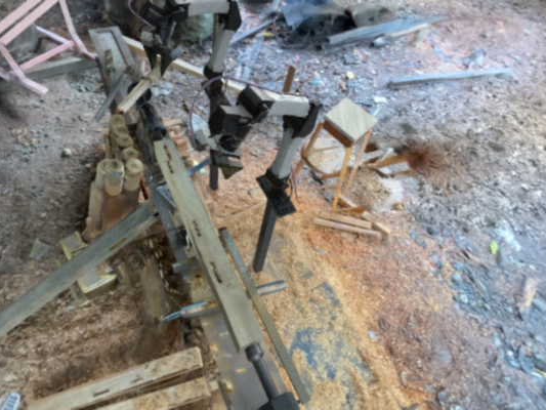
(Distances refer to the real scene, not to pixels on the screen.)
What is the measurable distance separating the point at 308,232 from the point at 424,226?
82.7 centimetres

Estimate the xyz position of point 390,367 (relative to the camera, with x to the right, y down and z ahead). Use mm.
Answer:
(613, 848, 1942)

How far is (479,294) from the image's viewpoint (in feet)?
7.591

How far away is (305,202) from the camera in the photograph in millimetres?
2494

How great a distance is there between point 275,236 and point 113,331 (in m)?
1.002

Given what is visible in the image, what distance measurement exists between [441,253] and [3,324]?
239.9 cm

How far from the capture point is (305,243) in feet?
7.385

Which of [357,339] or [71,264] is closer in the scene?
[71,264]

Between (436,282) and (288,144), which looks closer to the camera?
(288,144)

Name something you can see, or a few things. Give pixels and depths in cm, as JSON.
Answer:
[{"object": "wooden stool", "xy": [351, 117], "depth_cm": 206.4}, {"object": "mortised wooden post", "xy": [174, 170], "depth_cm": 123.8}]

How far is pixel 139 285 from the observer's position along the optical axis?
6.181 feet

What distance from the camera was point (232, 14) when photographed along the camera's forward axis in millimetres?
1476

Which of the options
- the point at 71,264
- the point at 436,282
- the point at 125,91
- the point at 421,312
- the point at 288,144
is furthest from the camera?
the point at 436,282

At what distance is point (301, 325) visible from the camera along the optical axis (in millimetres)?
1907

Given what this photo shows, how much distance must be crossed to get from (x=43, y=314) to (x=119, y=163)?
103.7cm

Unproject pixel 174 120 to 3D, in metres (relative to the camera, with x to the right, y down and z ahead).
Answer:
(-0.639, -0.547, 2.357)

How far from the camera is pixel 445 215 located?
2.598 metres

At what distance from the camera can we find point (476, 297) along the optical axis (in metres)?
2.300
